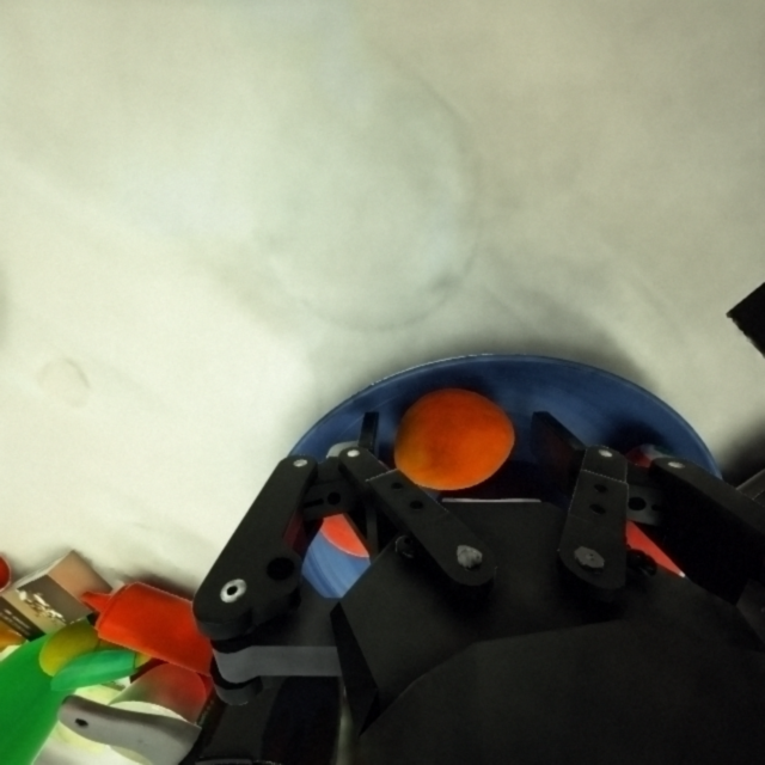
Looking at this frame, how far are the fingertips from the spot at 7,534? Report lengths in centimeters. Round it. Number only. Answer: 35
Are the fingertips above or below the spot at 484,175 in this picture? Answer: below
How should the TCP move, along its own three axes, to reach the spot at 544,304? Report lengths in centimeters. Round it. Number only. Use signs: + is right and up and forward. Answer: [5, 6, 2]
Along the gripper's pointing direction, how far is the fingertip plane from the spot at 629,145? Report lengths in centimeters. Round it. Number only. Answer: 2
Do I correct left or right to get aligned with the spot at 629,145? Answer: right
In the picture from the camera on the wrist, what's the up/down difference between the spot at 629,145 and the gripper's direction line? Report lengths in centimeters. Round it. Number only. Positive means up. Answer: 13
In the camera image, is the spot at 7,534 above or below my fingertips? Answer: below
